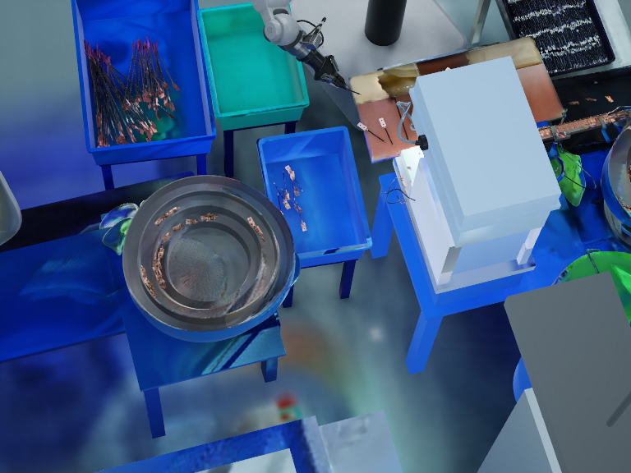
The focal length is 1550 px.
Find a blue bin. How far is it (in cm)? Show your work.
Position in the image: (329, 147)
Edge pixels: (300, 132), (328, 263)
Apparent size = √((328 − 300)² + (263 − 132)²) = 134 px
True size ≈ 43.7 cm
Depth = focal length × true size ÷ apparent size = 1550 × 43.7 ÷ 134 = 505.5 cm
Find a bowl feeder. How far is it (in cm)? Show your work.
Position in the image: (235, 267)
Edge pixels: (130, 295), (285, 218)
Apparent size = √((285 − 130)² + (295 − 218)²) = 173 px
True size ≈ 50.0 cm
Depth = focal length × true size ÷ apparent size = 1550 × 50.0 ÷ 173 = 448.0 cm
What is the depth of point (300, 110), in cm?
511.3
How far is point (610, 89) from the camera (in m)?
5.179
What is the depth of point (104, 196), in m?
5.164
